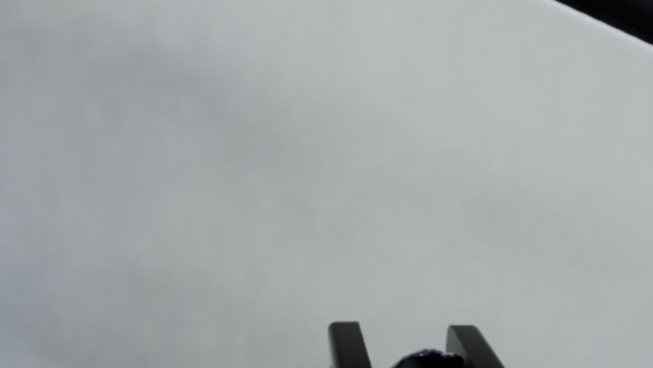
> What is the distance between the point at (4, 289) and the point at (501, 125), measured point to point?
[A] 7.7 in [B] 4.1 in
A
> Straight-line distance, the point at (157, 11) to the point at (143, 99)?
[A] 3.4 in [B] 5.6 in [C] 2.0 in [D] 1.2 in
D
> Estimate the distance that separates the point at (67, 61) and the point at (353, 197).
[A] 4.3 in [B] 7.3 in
A
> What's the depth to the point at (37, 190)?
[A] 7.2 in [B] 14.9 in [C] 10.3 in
C
